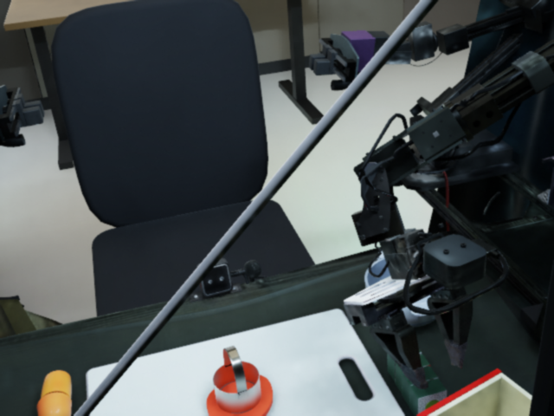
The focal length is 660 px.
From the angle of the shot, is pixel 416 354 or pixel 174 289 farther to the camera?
pixel 174 289

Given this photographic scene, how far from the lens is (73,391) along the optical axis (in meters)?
0.862

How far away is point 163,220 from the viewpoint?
1.503m

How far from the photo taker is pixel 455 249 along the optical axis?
613 millimetres

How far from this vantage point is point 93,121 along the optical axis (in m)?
1.414

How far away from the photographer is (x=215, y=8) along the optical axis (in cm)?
140.2

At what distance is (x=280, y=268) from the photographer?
1.304 m

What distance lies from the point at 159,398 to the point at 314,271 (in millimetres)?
335

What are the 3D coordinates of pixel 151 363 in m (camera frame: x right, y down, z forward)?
(-0.169, 0.208, 0.886)

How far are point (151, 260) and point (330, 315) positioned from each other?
53.3 centimetres

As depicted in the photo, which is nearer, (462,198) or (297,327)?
(297,327)

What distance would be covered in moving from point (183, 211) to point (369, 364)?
0.787 meters

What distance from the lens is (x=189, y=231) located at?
144.7cm

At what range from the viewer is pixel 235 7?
1414mm

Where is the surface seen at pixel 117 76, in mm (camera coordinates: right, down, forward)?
(-337, -277, 1393)

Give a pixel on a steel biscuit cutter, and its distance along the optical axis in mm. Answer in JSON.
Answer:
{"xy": [236, 406], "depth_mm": 781}

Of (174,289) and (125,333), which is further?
(174,289)

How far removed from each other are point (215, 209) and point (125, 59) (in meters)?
0.389
